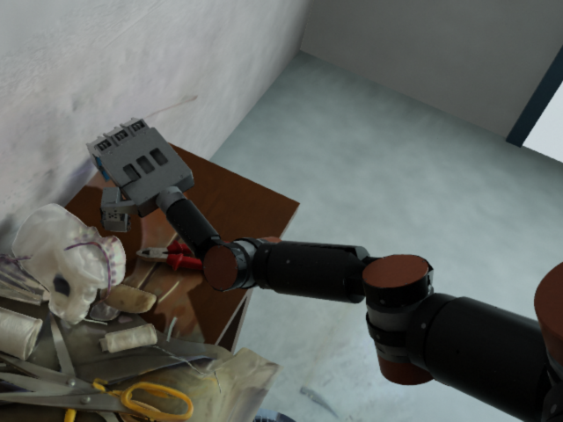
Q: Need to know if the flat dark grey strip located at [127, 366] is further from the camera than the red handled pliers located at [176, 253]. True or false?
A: false
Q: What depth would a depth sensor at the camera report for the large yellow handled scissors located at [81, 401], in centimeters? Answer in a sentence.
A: In this image, the depth of the large yellow handled scissors located at [81, 401] is roughly 88.6 centimeters.
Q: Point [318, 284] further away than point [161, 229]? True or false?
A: false
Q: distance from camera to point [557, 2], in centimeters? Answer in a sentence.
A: The distance from the camera to point [557, 2] comes out to 209.2 centimeters.
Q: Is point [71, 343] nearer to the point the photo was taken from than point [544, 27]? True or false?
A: true
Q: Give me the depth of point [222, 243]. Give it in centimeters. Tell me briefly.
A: Point [222, 243] has a depth from the camera of 93.5 centimeters.
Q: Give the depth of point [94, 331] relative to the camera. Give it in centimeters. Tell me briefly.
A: The z-distance from the camera to point [94, 331] is 98.9 centimeters.
